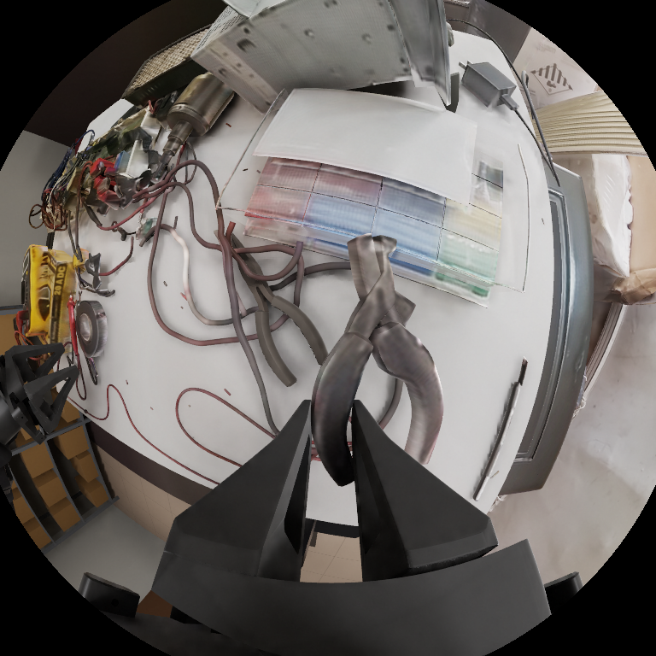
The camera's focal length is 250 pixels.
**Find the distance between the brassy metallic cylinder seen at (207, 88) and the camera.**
14.4 centimeters

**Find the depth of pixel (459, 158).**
12.3 centimeters

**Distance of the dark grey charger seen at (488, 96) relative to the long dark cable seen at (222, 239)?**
27.7 centimeters

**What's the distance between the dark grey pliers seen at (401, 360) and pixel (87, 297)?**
41.1 centimeters

